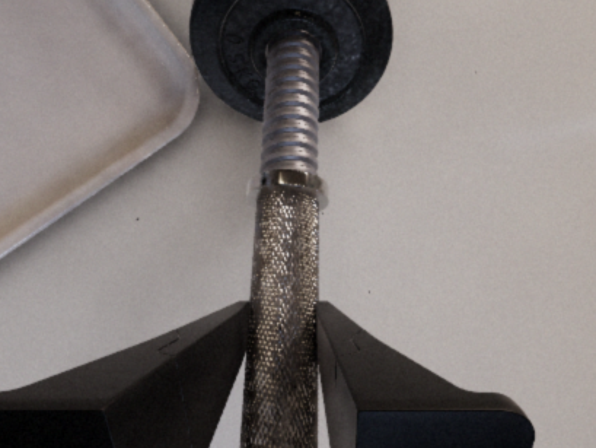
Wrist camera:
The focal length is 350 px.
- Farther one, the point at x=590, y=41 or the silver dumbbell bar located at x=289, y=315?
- The point at x=590, y=41
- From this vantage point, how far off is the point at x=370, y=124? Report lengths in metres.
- Roughly 0.226 meters
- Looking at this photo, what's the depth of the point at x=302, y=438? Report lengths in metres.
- Roughly 0.106 meters
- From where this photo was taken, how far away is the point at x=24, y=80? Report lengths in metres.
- Roughly 0.177 meters
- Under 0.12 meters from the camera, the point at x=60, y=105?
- No
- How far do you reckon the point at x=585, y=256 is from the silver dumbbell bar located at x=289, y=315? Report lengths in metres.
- Roughly 0.297 meters
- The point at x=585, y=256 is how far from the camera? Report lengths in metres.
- Roughly 0.279 meters
